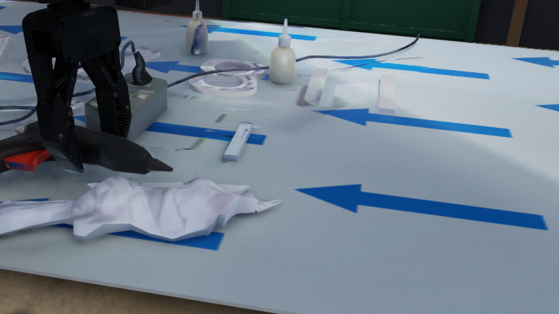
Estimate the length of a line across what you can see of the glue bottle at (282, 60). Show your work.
Actual size ≈ 6.2 cm
Edges: (281, 85), (283, 46)
Size in the image = √((283 − 281)² + (85 − 46)²) = 39 px
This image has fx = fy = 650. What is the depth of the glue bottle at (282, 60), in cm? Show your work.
Distance from the camera = focal length × actual size / size in the image = 650 × 6.2 / 39 = 103.3 cm
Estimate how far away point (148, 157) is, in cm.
66.8
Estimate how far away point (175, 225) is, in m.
0.645
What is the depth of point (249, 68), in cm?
105.6
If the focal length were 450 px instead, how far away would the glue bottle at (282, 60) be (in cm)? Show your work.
Distance from the camera = focal length × actual size / size in the image = 450 × 6.2 / 39 = 71.5 cm
